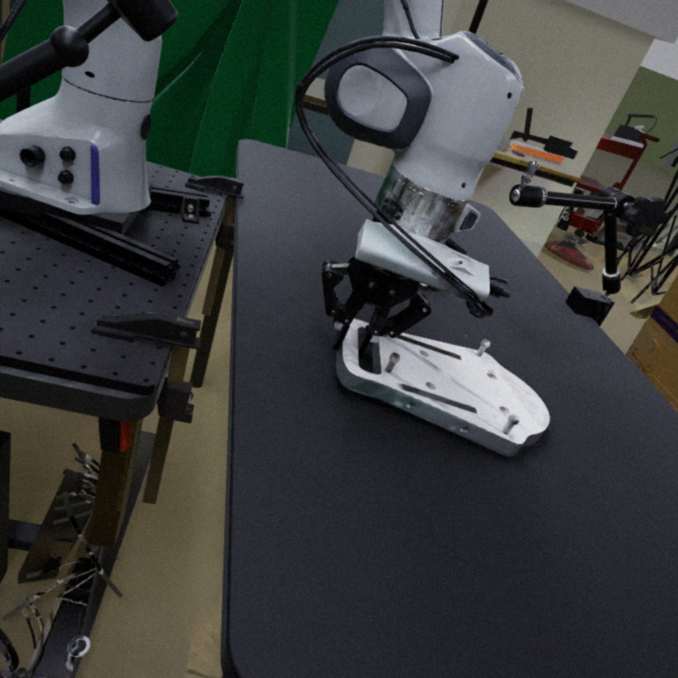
90 centimetres: is the white board at column 450, row 391 farther than that from the camera? (yes/no) -> no
How far away from the viewer does point column 443, row 442 sit in cm? No need to be exact. -> 67
What's the depth to point column 596, row 315 in cm? No need to be exact. -> 115
depth of point column 343, row 219
I need it in cm. No need to be exact. -> 118
How far from the camera would you say point column 450, row 351 is in cm? No need to be exact. -> 79
Looking from the camera, how much further away is point column 456, row 455 than point column 305, row 624 in cm? No need to be exact. -> 22
Can you estimate how far point column 443, row 442 is from the white board at column 450, row 391 in cm? No need to be exact. -> 7
How distant is point column 450, row 351 from point column 343, row 219 in cm? No need to be exact. -> 48
